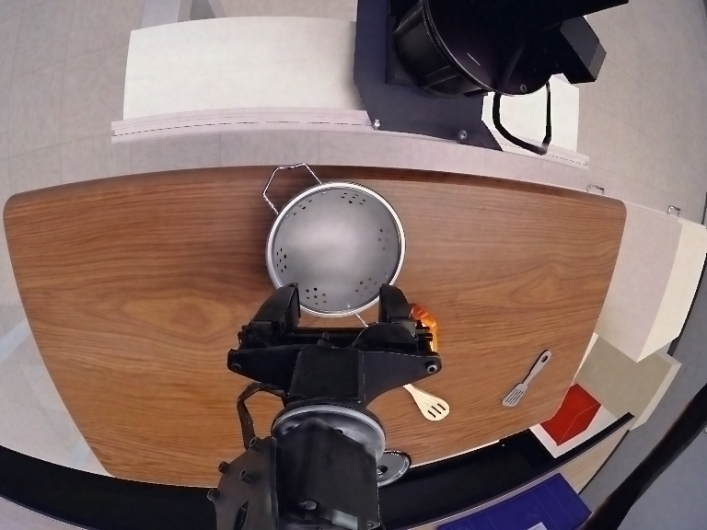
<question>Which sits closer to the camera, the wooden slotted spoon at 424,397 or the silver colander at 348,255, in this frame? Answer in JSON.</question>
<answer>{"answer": "silver colander"}</answer>
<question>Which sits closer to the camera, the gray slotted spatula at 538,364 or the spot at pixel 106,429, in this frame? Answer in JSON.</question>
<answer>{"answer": "spot at pixel 106,429"}</answer>
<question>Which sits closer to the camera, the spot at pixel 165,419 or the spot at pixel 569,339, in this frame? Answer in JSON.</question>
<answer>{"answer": "spot at pixel 165,419"}</answer>
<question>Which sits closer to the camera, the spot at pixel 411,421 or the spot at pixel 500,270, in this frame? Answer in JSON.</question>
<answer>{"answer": "spot at pixel 500,270"}</answer>
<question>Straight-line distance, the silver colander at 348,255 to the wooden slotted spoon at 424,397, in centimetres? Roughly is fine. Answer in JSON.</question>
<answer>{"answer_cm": 20}</answer>
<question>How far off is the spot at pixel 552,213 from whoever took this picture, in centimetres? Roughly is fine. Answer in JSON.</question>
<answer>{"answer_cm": 29}</answer>
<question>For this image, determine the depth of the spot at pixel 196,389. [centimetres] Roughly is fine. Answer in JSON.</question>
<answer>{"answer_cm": 27}</answer>
